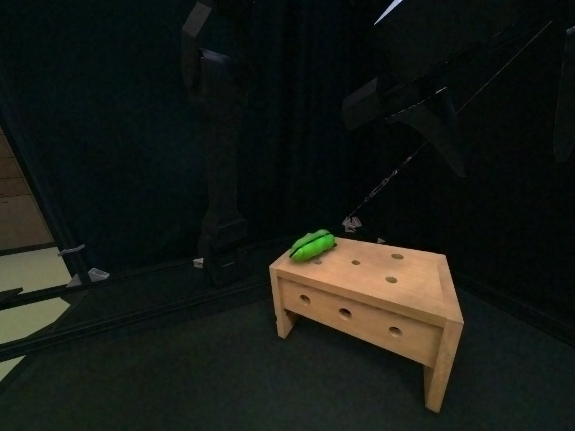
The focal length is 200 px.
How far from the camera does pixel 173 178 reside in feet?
1.667

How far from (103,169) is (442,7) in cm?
58.1

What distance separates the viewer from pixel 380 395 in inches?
8.95

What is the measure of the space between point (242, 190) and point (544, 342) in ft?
2.054

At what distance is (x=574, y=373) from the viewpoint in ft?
0.769

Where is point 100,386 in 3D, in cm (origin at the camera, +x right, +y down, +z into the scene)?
(-24.7, 22.6, 25.9)

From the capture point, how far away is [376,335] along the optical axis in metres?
0.222

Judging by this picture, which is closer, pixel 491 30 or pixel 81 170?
pixel 491 30

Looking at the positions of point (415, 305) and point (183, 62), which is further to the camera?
point (183, 62)

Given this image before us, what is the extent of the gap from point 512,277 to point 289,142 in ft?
1.748

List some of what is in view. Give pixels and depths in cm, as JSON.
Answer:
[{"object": "green toy pea pod", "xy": [309, 251], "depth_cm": 27.1}, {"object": "wooden toy workbench", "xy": [320, 294], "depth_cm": 24.7}]

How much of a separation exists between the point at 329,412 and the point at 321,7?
2.569 feet

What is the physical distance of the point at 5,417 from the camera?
23.4 cm

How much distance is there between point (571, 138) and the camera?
113mm

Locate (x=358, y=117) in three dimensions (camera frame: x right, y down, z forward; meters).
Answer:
(0.061, -0.085, 0.169)

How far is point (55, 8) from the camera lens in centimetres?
34.7

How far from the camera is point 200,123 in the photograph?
1.839ft

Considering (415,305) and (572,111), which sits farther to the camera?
(415,305)
